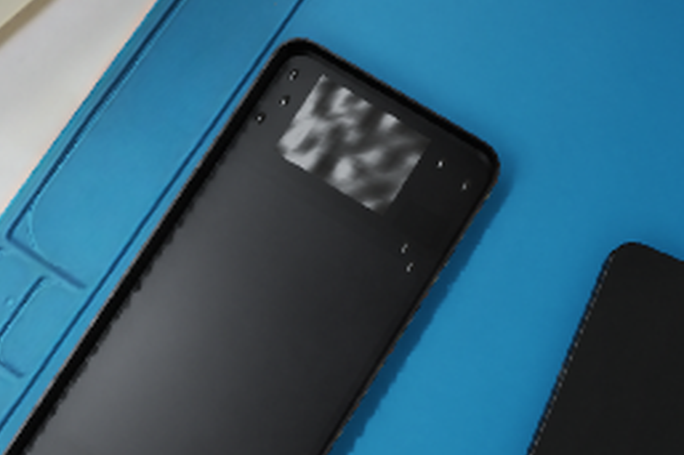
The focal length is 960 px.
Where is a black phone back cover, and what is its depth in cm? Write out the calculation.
Position in the image: (272, 331)
Endpoints: (136, 255), (361, 401)
Span in the image = sqrt((361 - 136)^2 + (401 - 255)^2) = 268 px
Actual span: about 7.3 cm
Distance from the camera = focal length * actual span / span in the image = 960 * 7.3 / 268 = 26.1 cm
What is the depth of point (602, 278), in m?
0.257
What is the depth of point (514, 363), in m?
0.261
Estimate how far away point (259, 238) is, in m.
0.264
